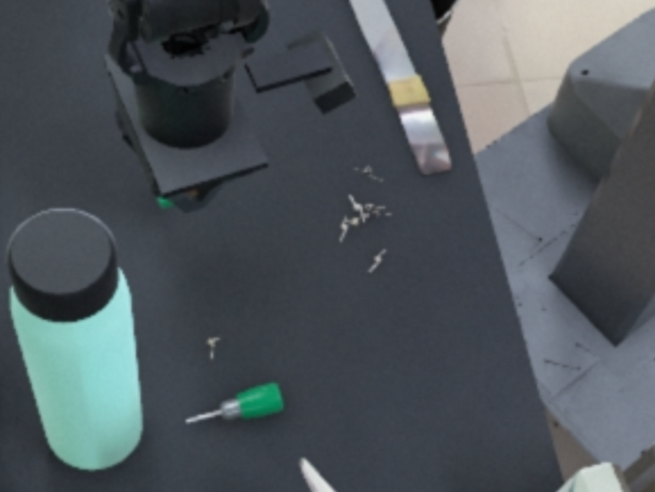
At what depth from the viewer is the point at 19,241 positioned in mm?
619

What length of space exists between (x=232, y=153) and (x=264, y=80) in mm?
48

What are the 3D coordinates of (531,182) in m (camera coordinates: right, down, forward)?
(0.264, -0.082, 1.640)

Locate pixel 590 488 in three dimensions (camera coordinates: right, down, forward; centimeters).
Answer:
(14.8, 13.6, 70.2)

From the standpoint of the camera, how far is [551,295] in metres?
1.56

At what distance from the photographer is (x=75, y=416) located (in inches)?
28.40

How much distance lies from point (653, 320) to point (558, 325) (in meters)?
0.12

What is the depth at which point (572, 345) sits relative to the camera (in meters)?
1.53

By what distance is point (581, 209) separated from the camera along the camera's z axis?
1.63 m

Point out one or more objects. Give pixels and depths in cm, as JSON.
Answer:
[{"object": "silver metal strip", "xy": [424, 139], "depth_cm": 94.8}, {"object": "teal water bottle", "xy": [89, 397], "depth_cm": 70.1}]

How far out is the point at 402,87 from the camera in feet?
3.18

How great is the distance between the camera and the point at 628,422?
148.4cm

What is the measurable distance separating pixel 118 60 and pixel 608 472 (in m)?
0.35

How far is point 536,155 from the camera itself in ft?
5.46
